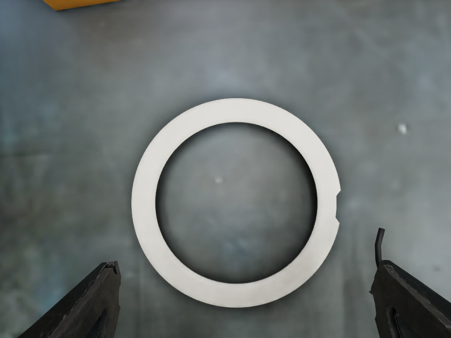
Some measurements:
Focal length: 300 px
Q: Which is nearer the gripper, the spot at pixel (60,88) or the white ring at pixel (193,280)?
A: white ring
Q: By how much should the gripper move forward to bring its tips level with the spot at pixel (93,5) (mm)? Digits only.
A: 82
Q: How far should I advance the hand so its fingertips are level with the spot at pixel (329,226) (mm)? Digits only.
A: 21
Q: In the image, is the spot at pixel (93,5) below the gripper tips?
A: no
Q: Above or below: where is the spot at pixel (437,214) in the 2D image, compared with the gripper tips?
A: above
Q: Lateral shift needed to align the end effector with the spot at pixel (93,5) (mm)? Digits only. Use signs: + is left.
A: 65
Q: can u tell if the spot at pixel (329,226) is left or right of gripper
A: right
